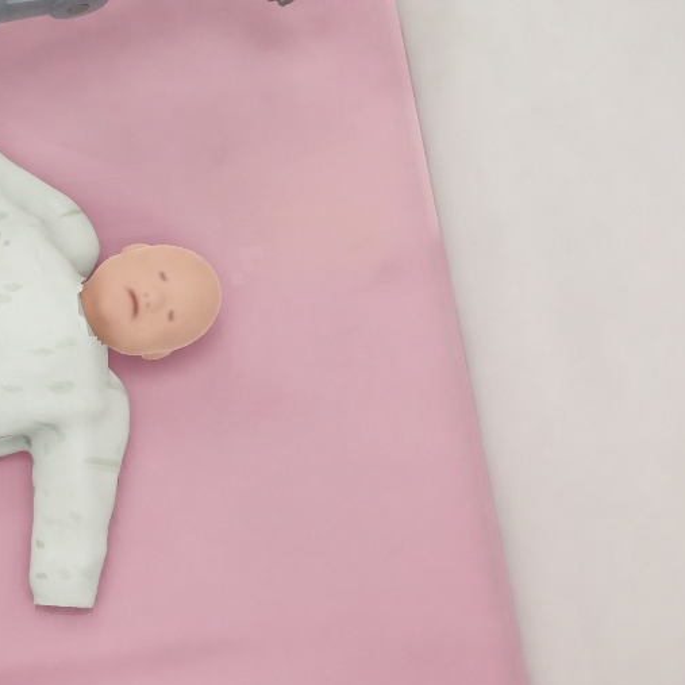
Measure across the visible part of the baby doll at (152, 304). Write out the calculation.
Physical size ≈ 10.5 cm
Edges: (124, 248), (174, 349)
Size in pixels = √((174 − 124)² + (349 − 248)²) = 113 px
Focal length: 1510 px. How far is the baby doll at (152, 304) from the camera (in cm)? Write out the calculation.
Distance from the camera = focal length × physical size / size in pixels = 1510 × 10.5 / 113 = 140.3 cm
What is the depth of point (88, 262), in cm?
140.1
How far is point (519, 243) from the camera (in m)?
1.40
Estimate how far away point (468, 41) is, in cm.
142.9
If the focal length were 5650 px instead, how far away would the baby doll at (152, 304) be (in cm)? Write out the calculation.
Distance from the camera = focal length × physical size / size in pixels = 5650 × 10.5 / 113 = 525.0 cm
